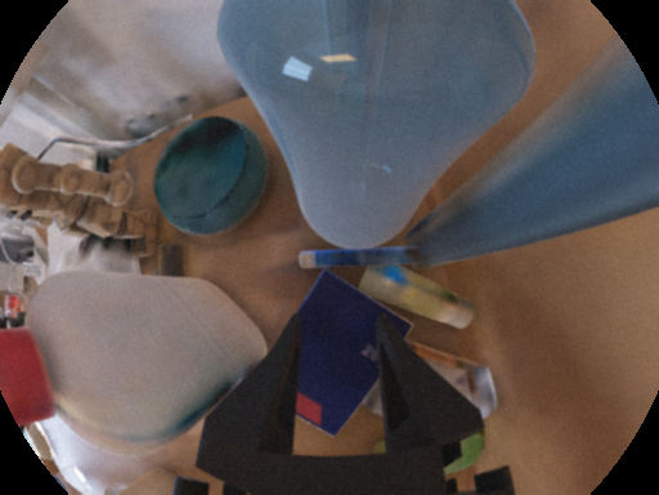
Prompt: How far is the yellow small tube located at (421,298) from the end of the gripper fingers? Use a full sentence.
Response: Measured at the fingertips, my distance to the yellow small tube located at (421,298) is 5.2 cm.

Prompt: How far must I translate sideways so my jaws align with the dark teal round bowl located at (247,205)? Use a full sentence.
Response: In the left-right direction, the dark teal round bowl located at (247,205) is displaced from the claw by 6.0 cm left.

Prompt: Left/right offset of the thin blue stick located at (306,258) with respect to the end effector? Use a full sentence.
Response: The left-right offset of the thin blue stick located at (306,258) with respect to the end effector is 1.9 cm left.

Prompt: Along the direction of approach, how far does the dark teal round bowl located at (247,205) lie ahead of the tips? Use a full sentence.
Response: Along where the gripper points, the separation between its tips and the dark teal round bowl located at (247,205) is 6.2 cm.

Prompt: What lateral offset do the fingertips have to make up to be aligned with the surface at (201,191)? Use a full sentence.
Response: Relative to the jaws, the side-to-side position of the surface at (201,191) is 8.8 cm left.

